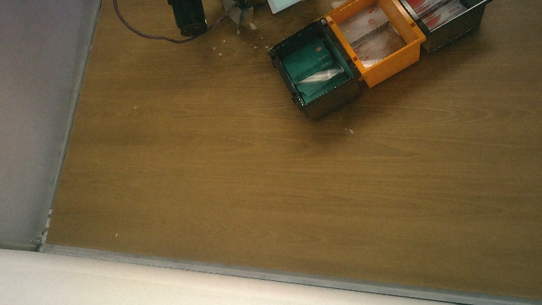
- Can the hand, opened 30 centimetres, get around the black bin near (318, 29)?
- Yes
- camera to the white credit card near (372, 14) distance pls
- 83.4 centimetres
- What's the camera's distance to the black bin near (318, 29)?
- 84.5 centimetres
